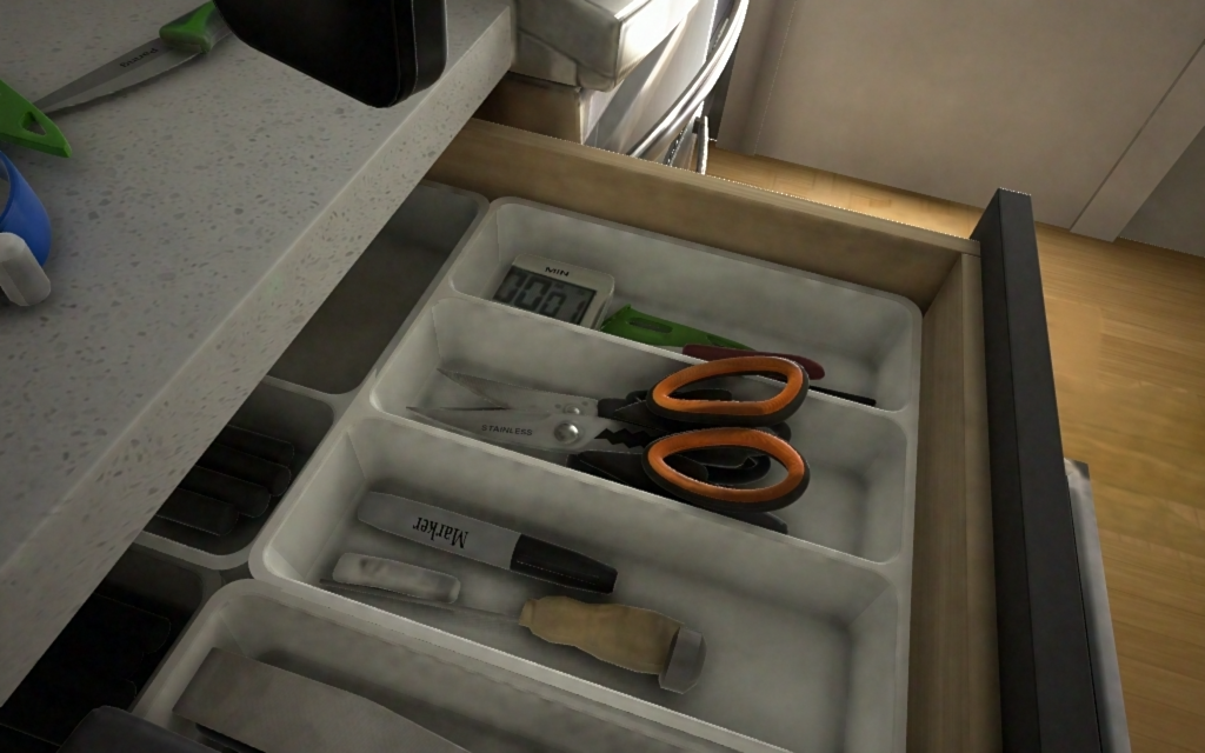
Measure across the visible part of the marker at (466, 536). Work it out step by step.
Real size ≈ 13.4 cm
Endpoints: (360, 503), (616, 583)
Size in pixels = √((616 − 360)² + (583 − 503)²) = 268 px
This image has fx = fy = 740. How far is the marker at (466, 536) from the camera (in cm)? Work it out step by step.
Depth = focal length × real size / size in pixels = 740 × 13.4 / 268 = 37.0 cm
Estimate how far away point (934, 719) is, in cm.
28.6
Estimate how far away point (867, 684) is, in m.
0.33
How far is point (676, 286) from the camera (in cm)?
49.1
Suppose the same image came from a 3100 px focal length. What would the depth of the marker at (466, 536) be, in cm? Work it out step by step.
Depth = focal length × real size / size in pixels = 3100 × 13.4 / 268 = 155.0 cm
